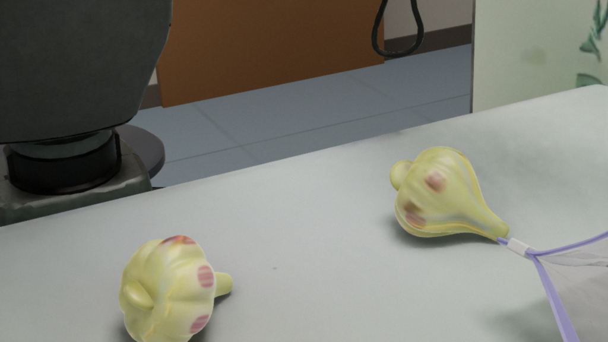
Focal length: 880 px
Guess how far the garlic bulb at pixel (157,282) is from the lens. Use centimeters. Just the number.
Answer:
48.3
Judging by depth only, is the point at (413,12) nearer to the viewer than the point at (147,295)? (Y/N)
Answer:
N.
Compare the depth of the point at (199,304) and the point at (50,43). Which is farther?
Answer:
point at (50,43)
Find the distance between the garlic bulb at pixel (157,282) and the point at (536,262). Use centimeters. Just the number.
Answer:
20.4
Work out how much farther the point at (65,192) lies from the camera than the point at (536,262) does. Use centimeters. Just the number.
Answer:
25.2
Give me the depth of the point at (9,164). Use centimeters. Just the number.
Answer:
72.8
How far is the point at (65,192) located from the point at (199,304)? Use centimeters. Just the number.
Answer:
27.7
